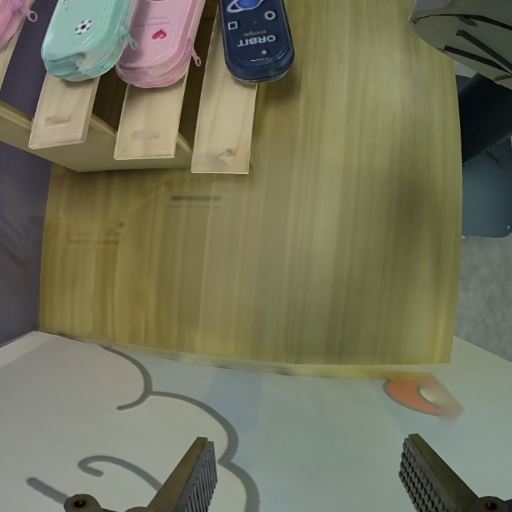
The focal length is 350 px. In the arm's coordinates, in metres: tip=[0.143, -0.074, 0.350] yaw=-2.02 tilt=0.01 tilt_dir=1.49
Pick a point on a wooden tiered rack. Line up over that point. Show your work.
Wooden tiered rack: at (231, 107)
Going straight down, the gripper lands at: (298, 334)
Offset right in the picture ≈ -0.074 m
Offset up in the picture ≈ 0.263 m
Picture right, in the arm's axes = (cos(yaw), sin(yaw)) = (cos(-2.02), sin(-2.02)) = (-0.434, -0.901)
Picture up, in the arm's axes = (-sin(yaw), cos(yaw)) = (0.901, -0.434)
Move = offset right × picture right + offset up × picture up = -0.074 × (-0.434, -0.901) + 0.263 × (0.901, -0.434) = (0.269, -0.047) m
Goal = tip + move = (0.143, -0.074) + (0.269, -0.047) = (0.412, -0.121) m
Distance to move = √(0.269² + (-0.047)²) = 0.273 m
Lined up already (within 0.02 m)? 0.273 ≥ 0.02, so no
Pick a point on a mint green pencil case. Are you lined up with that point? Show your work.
Mint green pencil case: at (90, 30)
Going straight down, the gripper lands at: (298, 334)
Offset right in the picture ≈ -0.163 m
Offset up in the picture ≈ 0.271 m
Picture right, in the arm's axes = (cos(yaw), sin(yaw)) = (cos(-2.02), sin(-2.02)) = (-0.434, -0.901)
Picture up, in the arm's axes = (-sin(yaw), cos(yaw)) = (0.901, -0.434)
Move = offset right × picture right + offset up × picture up = -0.163 × (-0.434, -0.901) + 0.271 × (0.901, -0.434) = (0.315, 0.029) m
Goal = tip + move = (0.143, -0.074) + (0.315, 0.029) = (0.458, -0.045) m
Distance to move = √(0.315² + 0.029²) = 0.316 m
Lined up (within 0.02 m)? 0.316 ≥ 0.02, so no
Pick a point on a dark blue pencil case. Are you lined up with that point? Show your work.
Dark blue pencil case: at (248, 42)
Going straight down, the gripper lands at: (298, 334)
Offset right in the picture ≈ -0.053 m
Offset up in the picture ≈ 0.323 m
Picture right, in the arm's axes = (cos(yaw), sin(yaw)) = (cos(-2.02), sin(-2.02)) = (-0.434, -0.901)
Picture up, in the arm's axes = (-sin(yaw), cos(yaw)) = (0.901, -0.434)
Move = offset right × picture right + offset up × picture up = -0.053 × (-0.434, -0.901) + 0.323 × (0.901, -0.434) = (0.314, -0.092) m
Goal = tip + move = (0.143, -0.074) + (0.314, -0.092) = (0.457, -0.166) m
Distance to move = √(0.314² + (-0.092)²) = 0.327 m
Lined up (within 0.02 m)? 0.327 ≥ 0.02, so no
